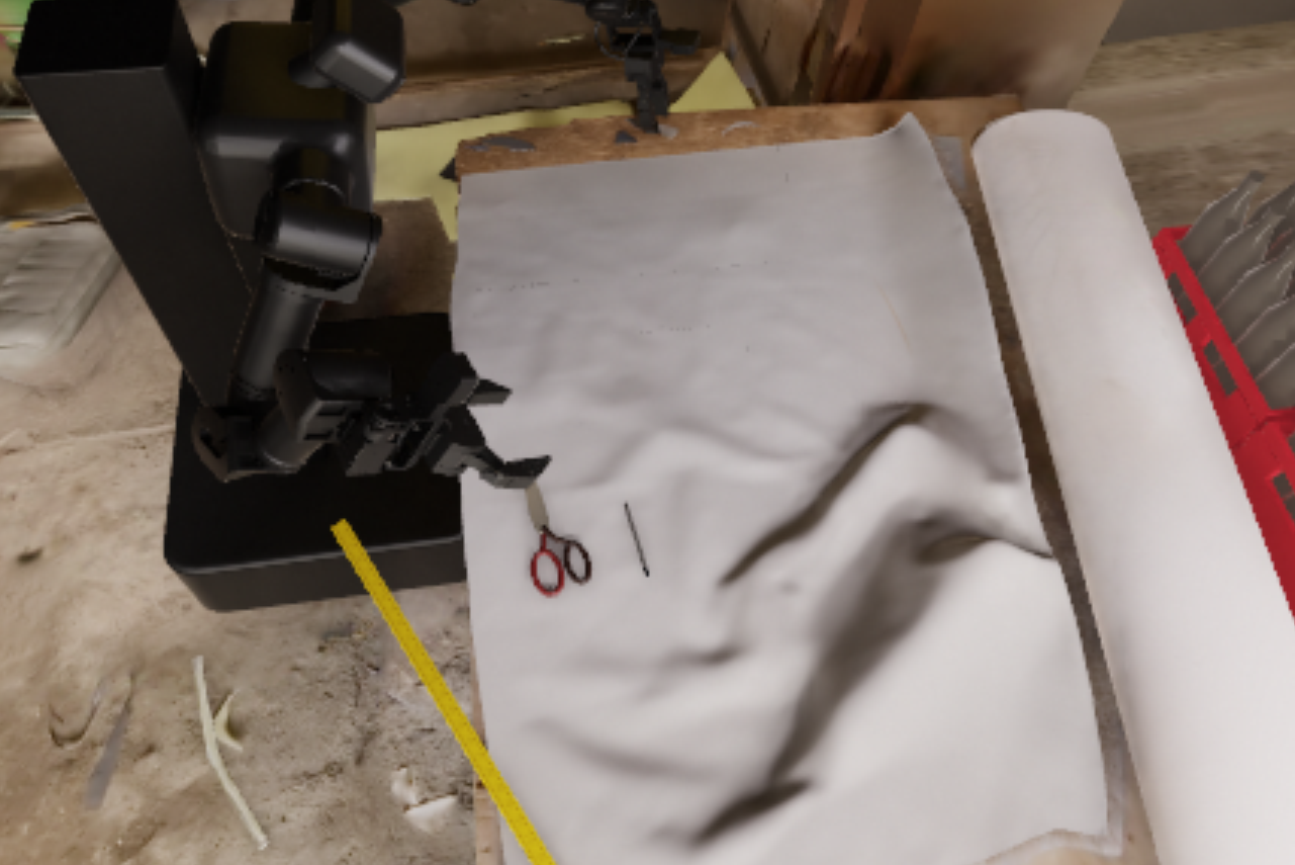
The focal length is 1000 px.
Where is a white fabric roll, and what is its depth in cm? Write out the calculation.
Position in the image: (1129, 450)
Endpoints: (1080, 563), (1247, 500)
Size in the image = √((1247 − 1080)² + (563 − 500)²) = 178 px
True size ≈ 27.1 cm
Distance from the camera = focal length × true size ÷ size in the image = 1000 × 27.1 ÷ 178 = 152.2 cm
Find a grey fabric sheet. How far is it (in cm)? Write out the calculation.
Position in the image: (777, 729)
Endpoints: (473, 644), (1030, 494)
Size in the image = √((1030 − 473)² + (644 − 494)²) = 577 px
True size ≈ 87.3 cm
Distance from the camera = focal length × true size ÷ size in the image = 1000 × 87.3 ÷ 577 = 151.3 cm
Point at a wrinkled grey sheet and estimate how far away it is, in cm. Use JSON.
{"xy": [799, 341], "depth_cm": 179.0}
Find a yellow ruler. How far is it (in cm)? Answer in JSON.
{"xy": [356, 556], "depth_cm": 153.5}
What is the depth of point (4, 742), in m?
2.025
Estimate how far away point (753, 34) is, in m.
2.792
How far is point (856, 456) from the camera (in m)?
1.647
